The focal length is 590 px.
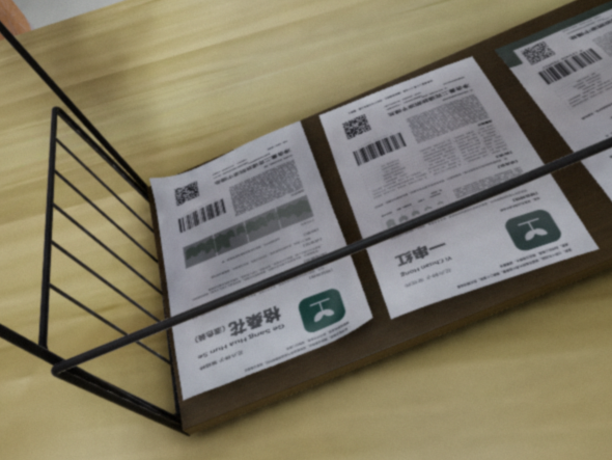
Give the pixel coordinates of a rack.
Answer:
[558,156]

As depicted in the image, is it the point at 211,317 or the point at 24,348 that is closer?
the point at 24,348

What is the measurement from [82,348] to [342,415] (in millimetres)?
184

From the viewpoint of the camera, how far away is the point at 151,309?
0.386 meters

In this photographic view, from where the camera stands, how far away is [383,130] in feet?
1.269

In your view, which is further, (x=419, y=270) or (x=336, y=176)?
(x=336, y=176)

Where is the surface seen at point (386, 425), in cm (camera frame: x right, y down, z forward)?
(4.1, 10.0, 29.9)

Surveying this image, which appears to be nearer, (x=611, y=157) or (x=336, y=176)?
(x=611, y=157)

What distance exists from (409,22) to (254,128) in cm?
15.1

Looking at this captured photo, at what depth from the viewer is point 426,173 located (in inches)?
14.04

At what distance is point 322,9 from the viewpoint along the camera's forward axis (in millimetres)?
513

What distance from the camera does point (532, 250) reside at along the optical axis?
0.309 metres

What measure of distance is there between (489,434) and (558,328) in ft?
0.216

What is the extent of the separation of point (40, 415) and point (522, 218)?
0.312 metres

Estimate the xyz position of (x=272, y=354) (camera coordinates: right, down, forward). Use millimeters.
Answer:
(-18, 68, 321)

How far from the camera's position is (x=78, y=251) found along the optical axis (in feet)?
1.432

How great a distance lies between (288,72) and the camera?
0.479 m

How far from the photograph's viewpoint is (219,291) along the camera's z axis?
0.354 m
